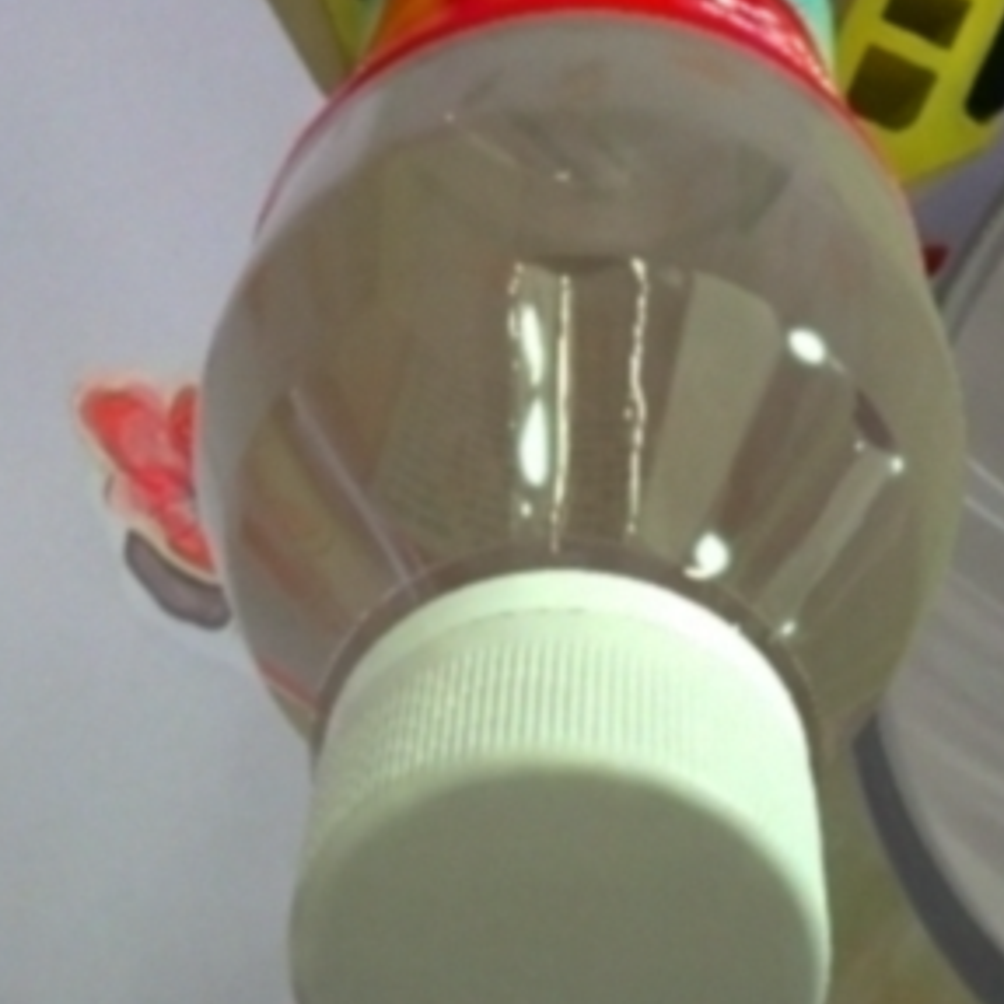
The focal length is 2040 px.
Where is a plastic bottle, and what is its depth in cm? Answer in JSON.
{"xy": [425, 407], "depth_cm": 13.4}
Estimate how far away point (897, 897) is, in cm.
68.7
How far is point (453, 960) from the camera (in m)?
0.109
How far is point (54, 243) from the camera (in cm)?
73.1
